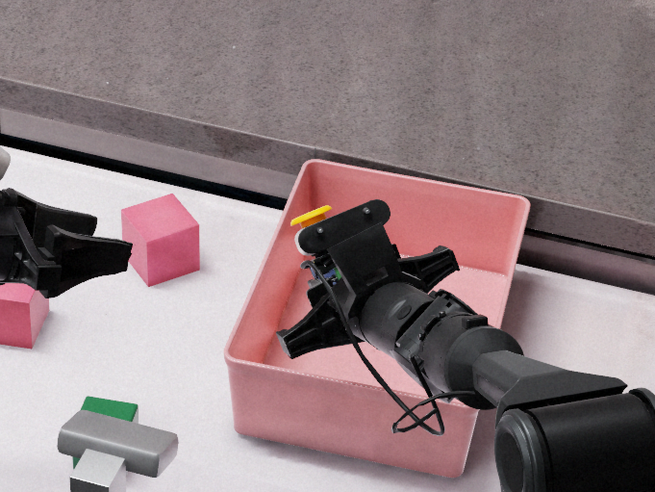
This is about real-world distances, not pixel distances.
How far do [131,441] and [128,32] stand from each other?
2.709 feet

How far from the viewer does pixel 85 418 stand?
127.0 cm

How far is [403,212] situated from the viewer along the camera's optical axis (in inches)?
70.83

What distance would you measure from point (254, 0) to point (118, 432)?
2.935ft

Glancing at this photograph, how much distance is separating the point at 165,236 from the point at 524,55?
49.3cm

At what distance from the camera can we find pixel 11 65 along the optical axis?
6.262 feet

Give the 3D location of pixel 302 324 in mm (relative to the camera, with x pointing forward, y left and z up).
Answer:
(1398, 20, -63)

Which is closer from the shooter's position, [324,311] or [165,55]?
[324,311]

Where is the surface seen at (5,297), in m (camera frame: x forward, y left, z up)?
(1.668, 0.305, -0.049)

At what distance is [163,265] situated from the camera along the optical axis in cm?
177.4

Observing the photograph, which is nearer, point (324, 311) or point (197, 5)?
point (324, 311)

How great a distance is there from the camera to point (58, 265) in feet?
4.347

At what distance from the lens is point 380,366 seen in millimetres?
1695

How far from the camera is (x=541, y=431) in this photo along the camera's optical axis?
1.024 meters

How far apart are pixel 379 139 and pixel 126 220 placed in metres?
0.278

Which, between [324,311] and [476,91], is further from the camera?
[476,91]

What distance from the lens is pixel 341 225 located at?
1.359m

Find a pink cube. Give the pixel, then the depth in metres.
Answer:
(149, 222), 1.767 metres
